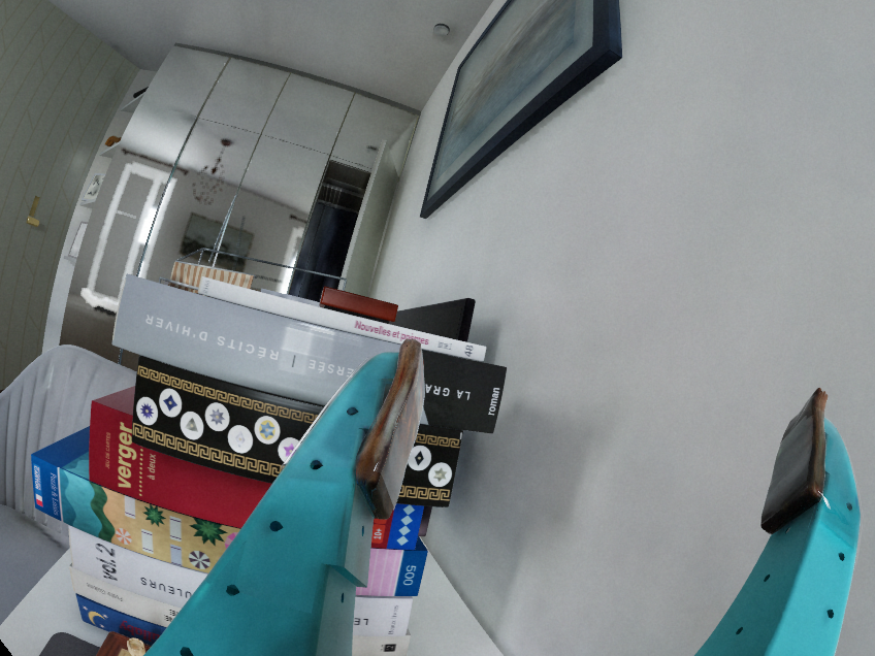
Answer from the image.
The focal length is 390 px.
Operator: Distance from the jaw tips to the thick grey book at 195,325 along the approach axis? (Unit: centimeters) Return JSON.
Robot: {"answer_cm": 8.0}
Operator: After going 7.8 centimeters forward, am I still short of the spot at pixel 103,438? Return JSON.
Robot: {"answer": false}
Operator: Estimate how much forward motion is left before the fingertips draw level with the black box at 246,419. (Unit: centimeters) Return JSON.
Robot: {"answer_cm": 5.1}
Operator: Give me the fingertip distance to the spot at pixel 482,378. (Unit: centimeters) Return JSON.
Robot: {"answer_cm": 16.3}
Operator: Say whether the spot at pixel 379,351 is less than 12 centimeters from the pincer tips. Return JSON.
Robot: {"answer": false}
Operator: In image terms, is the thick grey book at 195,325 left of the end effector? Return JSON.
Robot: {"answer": true}
